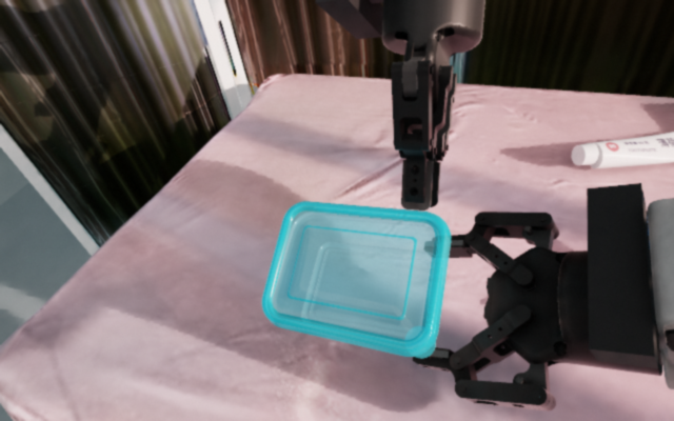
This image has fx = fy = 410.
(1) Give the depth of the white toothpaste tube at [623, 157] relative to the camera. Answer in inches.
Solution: Estimated at 20.3 inches.
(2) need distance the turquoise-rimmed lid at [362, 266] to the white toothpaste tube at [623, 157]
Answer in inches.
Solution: Roughly 16.2 inches.
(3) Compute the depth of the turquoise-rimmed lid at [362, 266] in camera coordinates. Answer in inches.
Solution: Maybe 12.4 inches.
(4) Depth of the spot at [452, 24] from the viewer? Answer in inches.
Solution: The camera is 10.9 inches from the spot at [452, 24].
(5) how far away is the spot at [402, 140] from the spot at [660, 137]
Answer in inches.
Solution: roughly 18.3 inches
